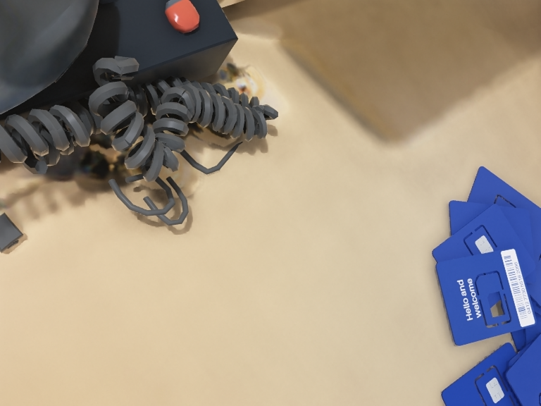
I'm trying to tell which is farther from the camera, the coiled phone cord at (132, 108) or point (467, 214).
My answer is point (467, 214).
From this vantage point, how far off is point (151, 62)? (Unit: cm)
It's 18.8 centimeters away.
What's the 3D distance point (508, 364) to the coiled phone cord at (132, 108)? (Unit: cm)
About 22.8 centimeters apart.
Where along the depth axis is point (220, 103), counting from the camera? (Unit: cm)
Close to 20.0 centimeters.
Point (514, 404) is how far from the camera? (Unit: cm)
Around 25.8 centimeters.
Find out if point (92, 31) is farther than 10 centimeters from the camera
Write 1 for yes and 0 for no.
1
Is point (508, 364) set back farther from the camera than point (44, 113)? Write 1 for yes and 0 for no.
1
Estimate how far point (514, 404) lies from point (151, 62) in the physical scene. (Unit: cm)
About 24.5 centimeters, straight-line.
